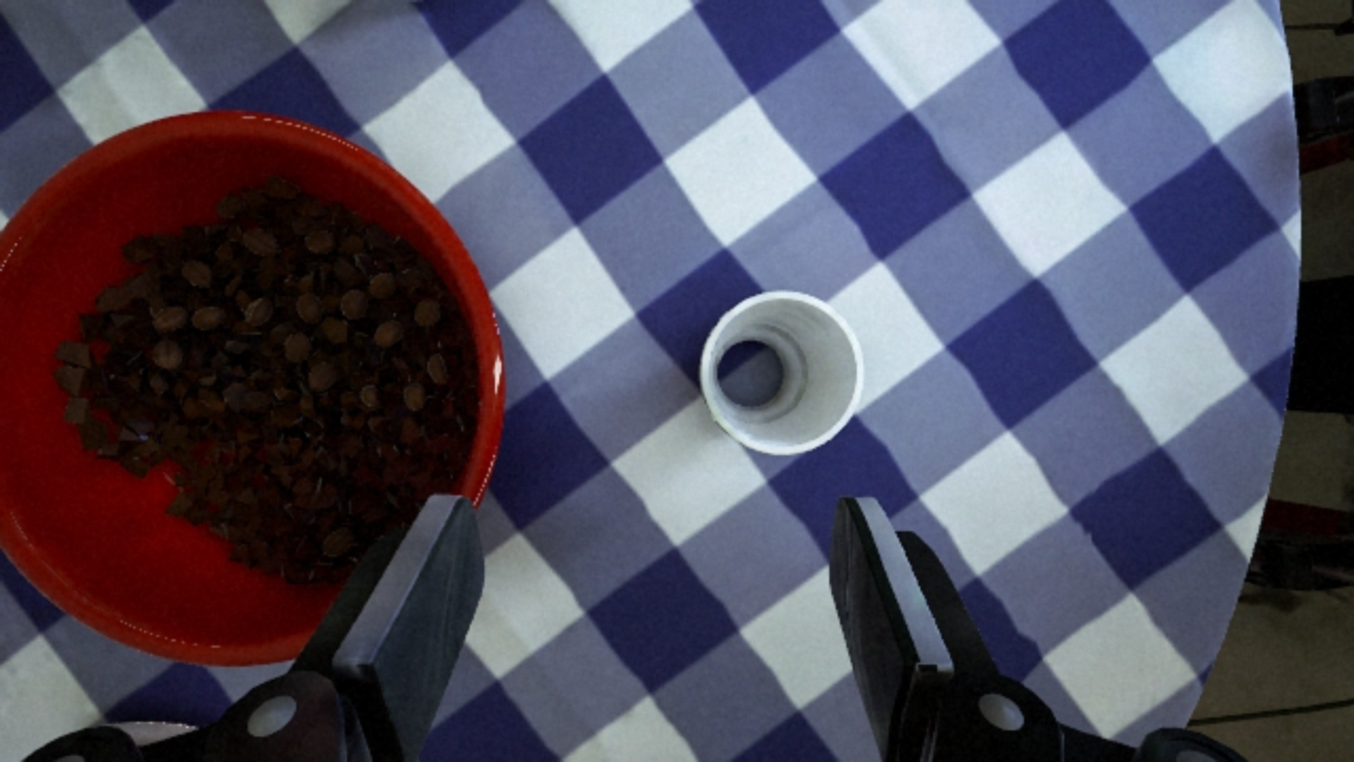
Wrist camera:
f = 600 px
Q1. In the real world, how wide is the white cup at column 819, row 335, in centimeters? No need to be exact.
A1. 4 cm

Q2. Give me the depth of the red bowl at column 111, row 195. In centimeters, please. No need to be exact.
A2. 18 cm

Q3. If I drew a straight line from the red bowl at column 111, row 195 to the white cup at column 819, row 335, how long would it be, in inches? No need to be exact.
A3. 9 in

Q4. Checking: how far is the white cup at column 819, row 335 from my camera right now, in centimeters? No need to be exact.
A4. 18 cm

